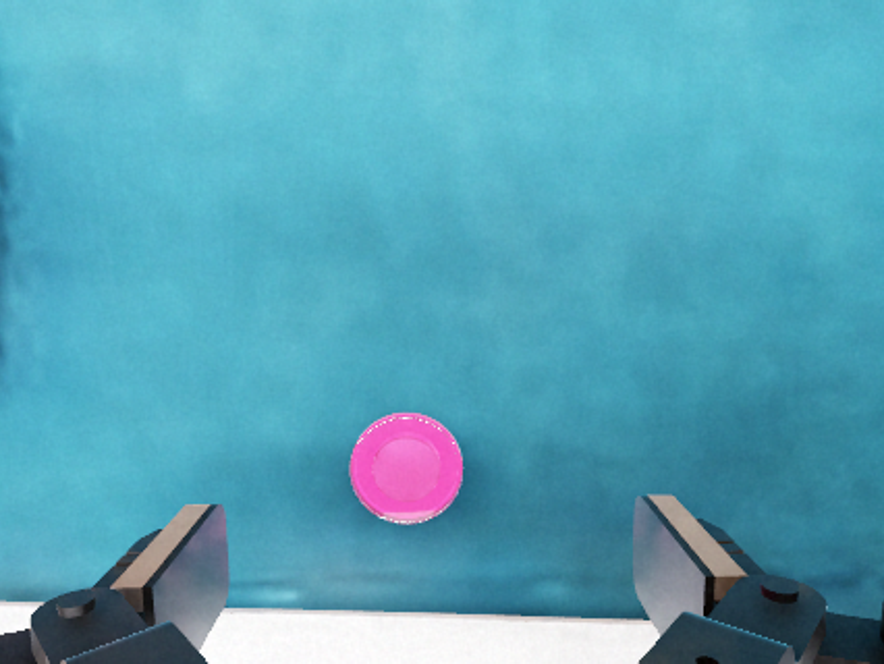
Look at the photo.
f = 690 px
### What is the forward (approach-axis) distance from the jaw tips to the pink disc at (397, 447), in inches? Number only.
1.2

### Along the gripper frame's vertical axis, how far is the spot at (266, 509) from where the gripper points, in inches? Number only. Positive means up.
-0.4

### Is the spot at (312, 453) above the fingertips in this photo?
yes

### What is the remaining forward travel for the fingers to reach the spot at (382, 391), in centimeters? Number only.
3.7

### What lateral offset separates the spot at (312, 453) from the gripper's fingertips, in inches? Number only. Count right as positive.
-1.3

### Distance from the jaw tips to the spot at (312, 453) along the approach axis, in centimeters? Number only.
3.8

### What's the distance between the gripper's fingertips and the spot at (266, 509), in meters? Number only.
0.060

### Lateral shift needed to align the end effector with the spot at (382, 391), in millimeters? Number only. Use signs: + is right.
-13

